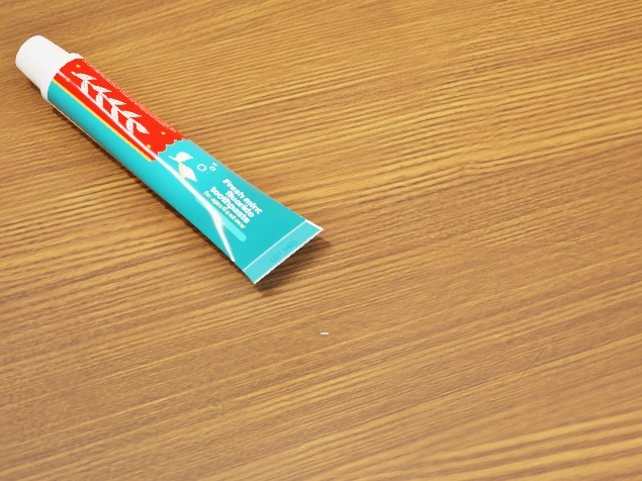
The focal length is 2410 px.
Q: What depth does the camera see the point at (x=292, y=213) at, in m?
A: 0.908m
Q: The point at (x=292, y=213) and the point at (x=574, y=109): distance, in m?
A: 0.128m
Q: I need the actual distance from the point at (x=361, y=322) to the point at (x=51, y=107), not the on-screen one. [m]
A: 0.161m
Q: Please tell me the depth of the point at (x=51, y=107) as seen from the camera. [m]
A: 0.954m
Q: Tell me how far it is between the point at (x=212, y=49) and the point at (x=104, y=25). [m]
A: 0.046m
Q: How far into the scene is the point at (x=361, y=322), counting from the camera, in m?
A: 0.888m
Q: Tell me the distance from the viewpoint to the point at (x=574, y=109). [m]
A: 0.957m
